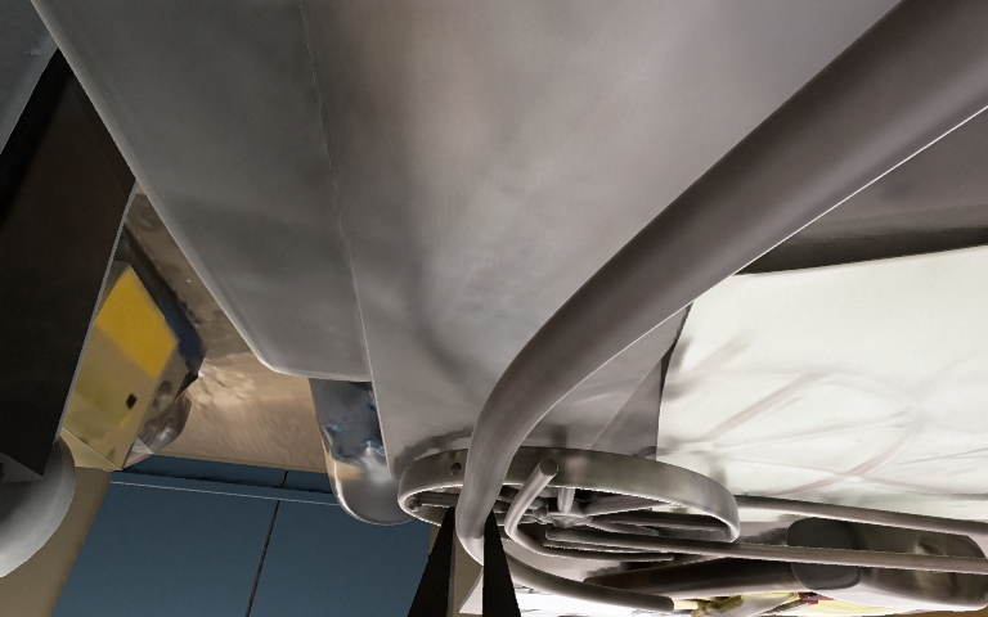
Tool tip moves 1 inch along its heading. Still short of the curved metal rod located at (x=524, y=500) afterwards? Return a boolean.
=> true
How far does the hand have to reach forward to get level with the metal wheel located at (x=588, y=509), in inches?
=> about 3.1 inches
Is the gripper pointing at the curved metal rod located at (x=524, y=500) tightly enough, meaning within 2 inches? Return a boolean.
=> false
how far left or right do the fingers have to go to be in line with the metal wheel located at (x=588, y=509)
Use inches.
=> 1.9 inches to the right
